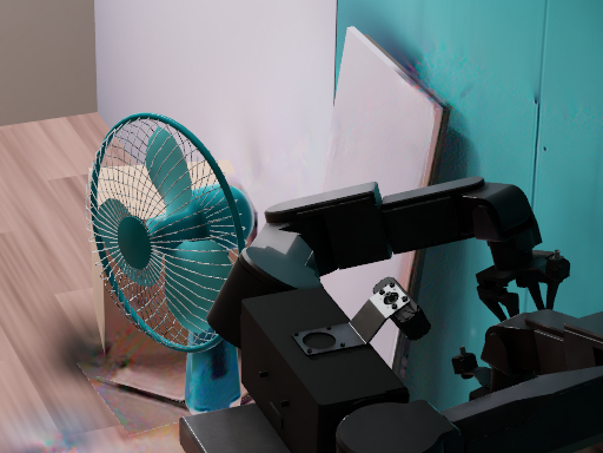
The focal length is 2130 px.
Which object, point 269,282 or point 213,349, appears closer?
point 269,282

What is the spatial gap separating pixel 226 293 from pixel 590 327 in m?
0.461

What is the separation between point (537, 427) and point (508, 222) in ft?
1.931

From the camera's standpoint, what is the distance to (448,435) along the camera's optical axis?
2.368m

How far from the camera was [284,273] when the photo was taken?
2.700 m

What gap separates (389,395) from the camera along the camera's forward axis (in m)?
2.444

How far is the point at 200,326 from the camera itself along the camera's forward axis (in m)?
3.337

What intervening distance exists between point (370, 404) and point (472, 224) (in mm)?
635

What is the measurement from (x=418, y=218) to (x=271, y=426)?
0.547m

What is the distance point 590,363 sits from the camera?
2591mm

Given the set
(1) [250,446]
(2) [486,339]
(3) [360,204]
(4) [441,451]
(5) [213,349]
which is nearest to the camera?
(4) [441,451]

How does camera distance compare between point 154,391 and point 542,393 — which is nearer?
point 542,393

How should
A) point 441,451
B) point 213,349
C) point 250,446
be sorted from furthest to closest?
point 213,349 → point 250,446 → point 441,451

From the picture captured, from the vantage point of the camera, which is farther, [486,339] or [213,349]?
[213,349]

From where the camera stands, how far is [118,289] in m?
3.406

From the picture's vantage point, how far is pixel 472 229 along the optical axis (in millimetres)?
3017

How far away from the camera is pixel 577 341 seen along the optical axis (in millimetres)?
2607

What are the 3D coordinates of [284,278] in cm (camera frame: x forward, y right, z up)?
(267.7, -2.1, -6.6)

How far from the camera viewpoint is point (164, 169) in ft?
10.951

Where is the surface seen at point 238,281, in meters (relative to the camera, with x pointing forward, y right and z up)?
(2.685, -0.080, -0.069)

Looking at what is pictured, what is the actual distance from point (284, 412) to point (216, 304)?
0.769ft

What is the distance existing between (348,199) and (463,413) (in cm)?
65.4

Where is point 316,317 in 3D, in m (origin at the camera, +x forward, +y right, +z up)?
(2.589, 0.018, -0.111)
